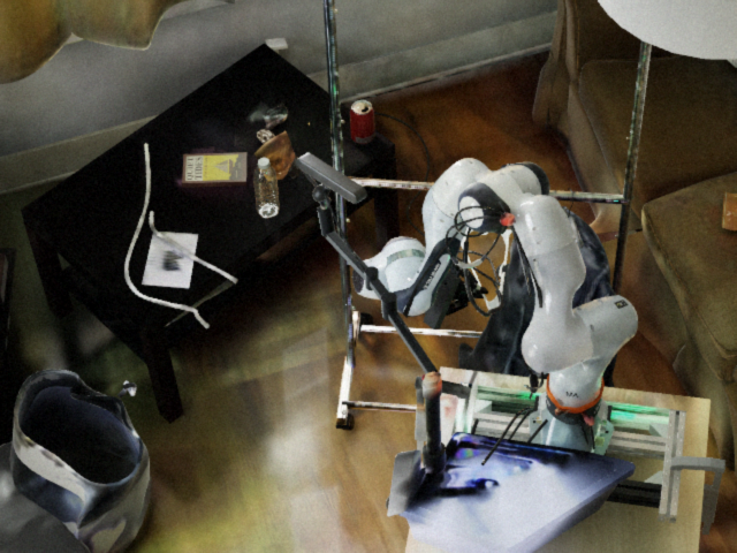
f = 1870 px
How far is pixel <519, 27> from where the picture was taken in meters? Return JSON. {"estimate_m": 5.90}
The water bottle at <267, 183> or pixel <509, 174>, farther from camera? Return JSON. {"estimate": "water bottle at <267, 183>"}
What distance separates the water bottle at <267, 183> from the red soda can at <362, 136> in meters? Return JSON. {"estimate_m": 0.37}
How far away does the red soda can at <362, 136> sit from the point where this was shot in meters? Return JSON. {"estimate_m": 5.17}
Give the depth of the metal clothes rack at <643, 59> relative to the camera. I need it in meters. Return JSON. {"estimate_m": 4.13}
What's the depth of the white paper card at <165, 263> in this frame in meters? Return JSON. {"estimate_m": 4.95}
